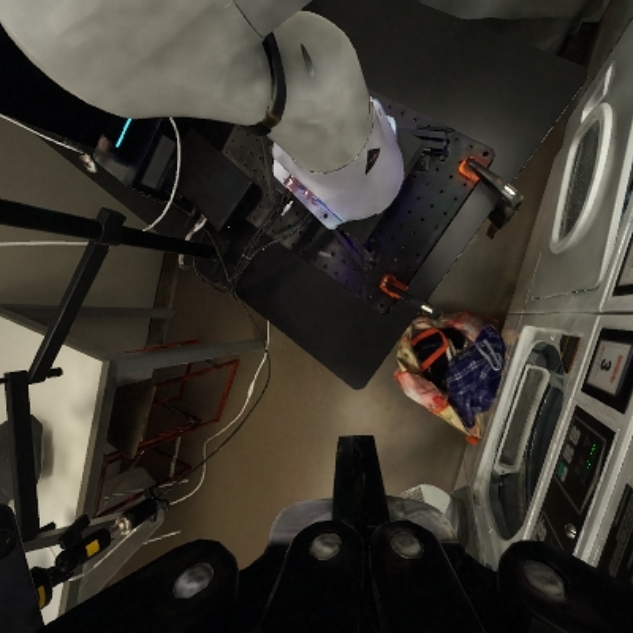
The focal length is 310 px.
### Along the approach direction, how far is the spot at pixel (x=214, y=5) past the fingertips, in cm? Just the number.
8.2

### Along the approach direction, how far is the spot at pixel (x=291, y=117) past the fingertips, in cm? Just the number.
17.3

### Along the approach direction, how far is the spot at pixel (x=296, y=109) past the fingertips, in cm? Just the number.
17.2

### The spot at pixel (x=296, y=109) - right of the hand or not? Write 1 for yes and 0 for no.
0

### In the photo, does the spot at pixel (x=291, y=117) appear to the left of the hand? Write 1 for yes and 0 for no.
1

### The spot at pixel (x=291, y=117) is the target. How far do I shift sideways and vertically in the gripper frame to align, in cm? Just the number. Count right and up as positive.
[-4.7, 19.8]

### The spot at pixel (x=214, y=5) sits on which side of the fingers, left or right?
left

